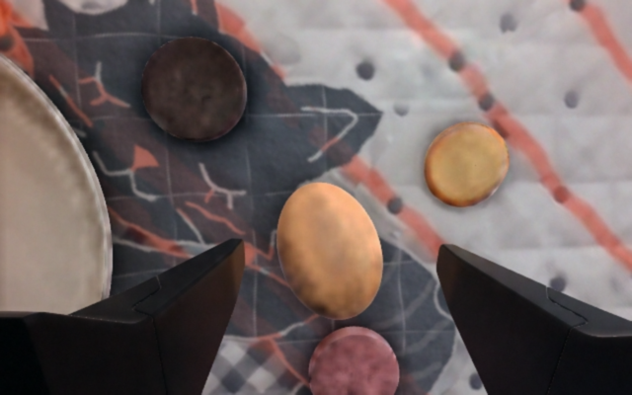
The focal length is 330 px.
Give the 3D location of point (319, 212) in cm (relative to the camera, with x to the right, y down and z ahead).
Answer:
(0.1, 0.6, 12.5)

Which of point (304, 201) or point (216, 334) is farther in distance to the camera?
point (304, 201)

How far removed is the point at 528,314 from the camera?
0.223 feet

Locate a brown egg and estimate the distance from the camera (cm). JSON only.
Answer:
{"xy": [342, 268], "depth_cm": 12.1}

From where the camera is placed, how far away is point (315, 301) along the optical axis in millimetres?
127

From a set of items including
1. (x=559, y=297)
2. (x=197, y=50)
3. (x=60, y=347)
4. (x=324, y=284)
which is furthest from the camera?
(x=197, y=50)

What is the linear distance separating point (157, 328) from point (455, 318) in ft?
0.261

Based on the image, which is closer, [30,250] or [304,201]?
[304,201]

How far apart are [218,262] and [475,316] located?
2.73 inches

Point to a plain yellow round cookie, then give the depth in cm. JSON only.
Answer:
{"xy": [473, 151], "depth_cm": 15.7}

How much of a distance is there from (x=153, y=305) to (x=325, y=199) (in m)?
0.076

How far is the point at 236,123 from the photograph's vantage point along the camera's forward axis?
0.154 m

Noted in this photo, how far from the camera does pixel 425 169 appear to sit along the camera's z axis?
0.162 m

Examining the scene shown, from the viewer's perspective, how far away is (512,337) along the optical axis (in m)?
0.073

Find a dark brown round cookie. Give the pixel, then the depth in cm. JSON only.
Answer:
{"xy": [193, 89], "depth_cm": 14.5}

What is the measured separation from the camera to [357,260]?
0.123 meters

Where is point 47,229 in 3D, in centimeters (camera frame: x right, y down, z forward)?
(-12.2, 1.5, 15.0)

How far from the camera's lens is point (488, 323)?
0.081m

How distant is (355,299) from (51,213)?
141 millimetres

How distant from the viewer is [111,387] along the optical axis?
5.0 cm
